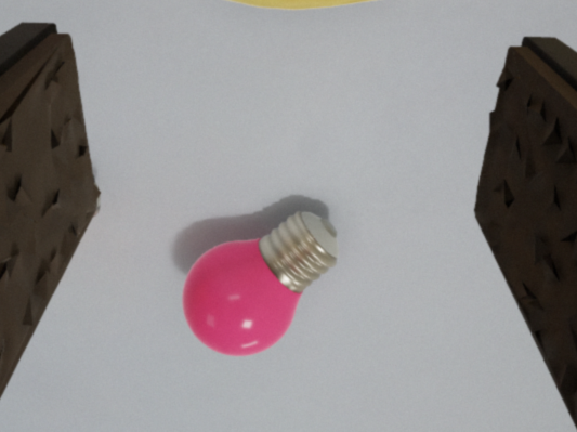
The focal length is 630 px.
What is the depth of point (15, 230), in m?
0.06
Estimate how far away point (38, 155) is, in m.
0.07
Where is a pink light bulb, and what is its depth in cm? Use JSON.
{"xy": [248, 276], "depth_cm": 22.1}
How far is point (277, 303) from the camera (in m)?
0.22
